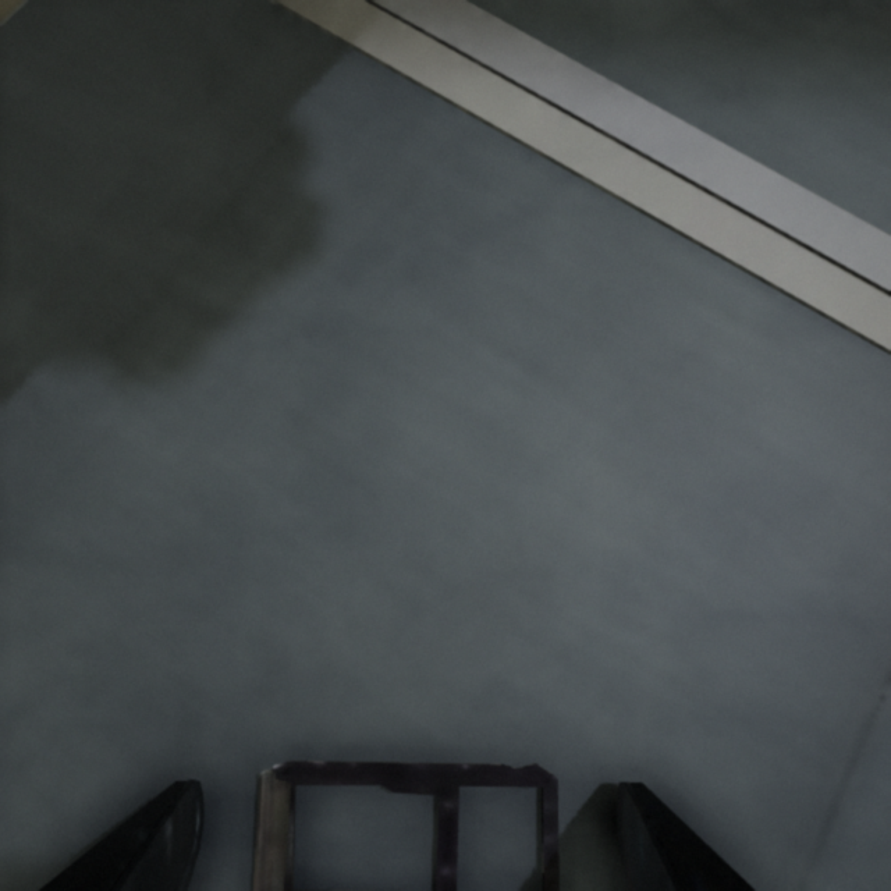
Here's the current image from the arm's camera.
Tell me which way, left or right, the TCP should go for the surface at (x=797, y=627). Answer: That's right.
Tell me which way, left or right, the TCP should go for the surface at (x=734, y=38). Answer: That's right.
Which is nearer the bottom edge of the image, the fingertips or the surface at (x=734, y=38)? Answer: The fingertips are nearer the bottom of the image than the surface at (x=734, y=38).
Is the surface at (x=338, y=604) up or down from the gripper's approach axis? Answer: It's up in the gripper's frame.
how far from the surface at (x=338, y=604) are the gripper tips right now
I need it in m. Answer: Estimated at 0.022 m.
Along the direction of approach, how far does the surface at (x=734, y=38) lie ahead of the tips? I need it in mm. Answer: Close to 40 mm.
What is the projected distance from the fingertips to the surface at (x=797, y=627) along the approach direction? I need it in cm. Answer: 0.8 cm or so.
